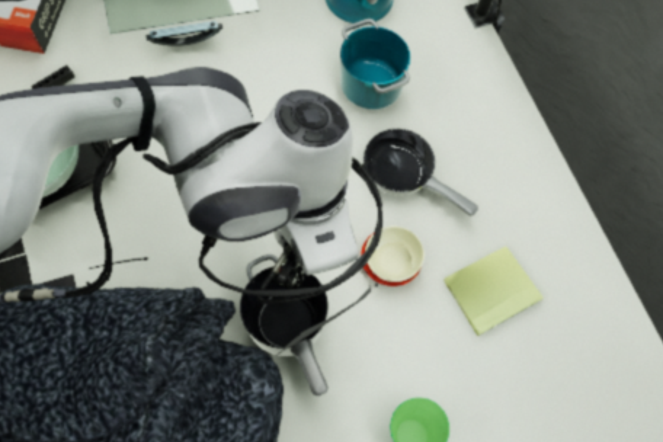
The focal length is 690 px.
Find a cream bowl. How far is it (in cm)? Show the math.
Position in the image: (399, 255)
Endpoints: (387, 280), (409, 230)
Apparent size = √((409 − 387)² + (280 − 230)²) = 55 px
True size ≈ 8.2 cm
Depth = focal length × true size ÷ apparent size = 690 × 8.2 ÷ 55 = 102.9 cm
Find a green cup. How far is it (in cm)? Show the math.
Position in the image: (409, 422)
Endpoints: (390, 427), (448, 427)
Apparent size = 448 − 390 = 58 px
True size ≈ 7.8 cm
Depth = focal length × true size ÷ apparent size = 690 × 7.8 ÷ 58 = 92.8 cm
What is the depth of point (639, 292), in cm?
173.3
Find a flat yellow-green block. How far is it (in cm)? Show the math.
Position in the image: (503, 292)
Endpoints: (477, 260), (510, 318)
Apparent size = √((510 − 477)² + (318 − 260)²) = 67 px
True size ≈ 10.2 cm
Depth = focal length × true size ÷ apparent size = 690 × 10.2 ÷ 67 = 105.0 cm
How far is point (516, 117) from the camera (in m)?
1.180
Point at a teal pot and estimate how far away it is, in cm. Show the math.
Position in the image: (383, 80)
Endpoints: (375, 20), (375, 108)
Apparent size = 108 − 20 = 88 px
True size ≈ 14.0 cm
Depth = focal length × true size ÷ apparent size = 690 × 14.0 ÷ 88 = 109.8 cm
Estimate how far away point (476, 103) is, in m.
1.183
